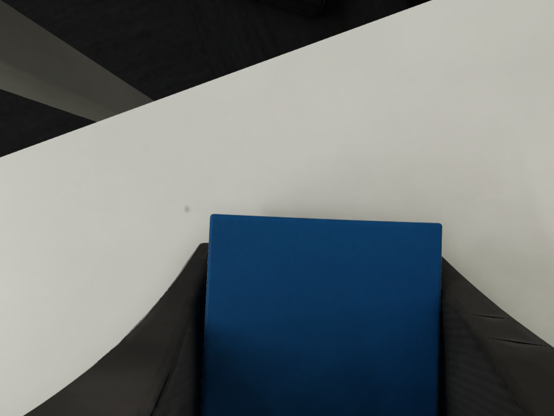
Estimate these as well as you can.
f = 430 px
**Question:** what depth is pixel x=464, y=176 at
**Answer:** 5.9 inches.

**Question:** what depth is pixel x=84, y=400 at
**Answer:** 2.6 inches.

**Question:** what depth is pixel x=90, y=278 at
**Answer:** 6.0 inches.

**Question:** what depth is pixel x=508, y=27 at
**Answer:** 5.8 inches.

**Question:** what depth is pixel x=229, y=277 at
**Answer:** 3.5 inches.

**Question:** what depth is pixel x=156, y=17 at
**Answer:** 34.2 inches.

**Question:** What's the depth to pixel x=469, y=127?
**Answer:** 5.9 inches.

